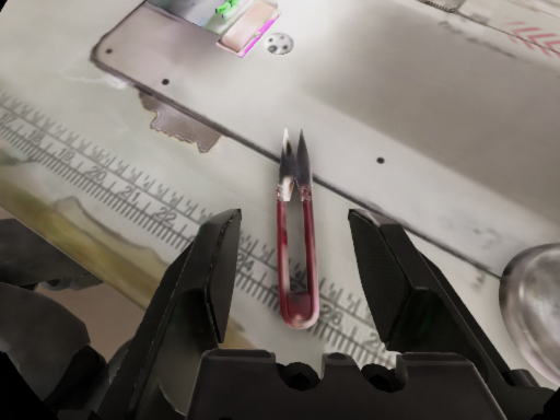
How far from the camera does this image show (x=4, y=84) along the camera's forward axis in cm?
16.6

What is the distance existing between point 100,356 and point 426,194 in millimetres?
304

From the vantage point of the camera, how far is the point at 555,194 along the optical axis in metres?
0.142

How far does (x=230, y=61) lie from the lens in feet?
0.566

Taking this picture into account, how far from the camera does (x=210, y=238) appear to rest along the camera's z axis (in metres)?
0.073

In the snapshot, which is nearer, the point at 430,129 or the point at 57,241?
the point at 57,241

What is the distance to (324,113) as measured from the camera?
15.9 centimetres

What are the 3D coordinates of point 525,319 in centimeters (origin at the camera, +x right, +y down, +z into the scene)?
(10.9, 4.9, 11.0)

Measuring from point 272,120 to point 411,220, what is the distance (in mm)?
102

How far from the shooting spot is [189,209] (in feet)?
0.455

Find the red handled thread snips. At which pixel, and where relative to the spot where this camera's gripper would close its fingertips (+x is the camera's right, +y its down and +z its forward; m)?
(299, 313), offset (0.002, 0.046, 0.003)

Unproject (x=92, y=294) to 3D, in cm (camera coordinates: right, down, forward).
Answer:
(-66.0, 29.8, 86.7)

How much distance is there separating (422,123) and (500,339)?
12.5cm

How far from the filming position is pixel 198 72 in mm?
169

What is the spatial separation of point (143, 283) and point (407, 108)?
0.188 meters

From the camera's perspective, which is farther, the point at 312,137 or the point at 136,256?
the point at 312,137

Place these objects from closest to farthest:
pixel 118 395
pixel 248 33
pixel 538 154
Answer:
1. pixel 118 395
2. pixel 538 154
3. pixel 248 33

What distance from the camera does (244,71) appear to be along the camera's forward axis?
0.557ft
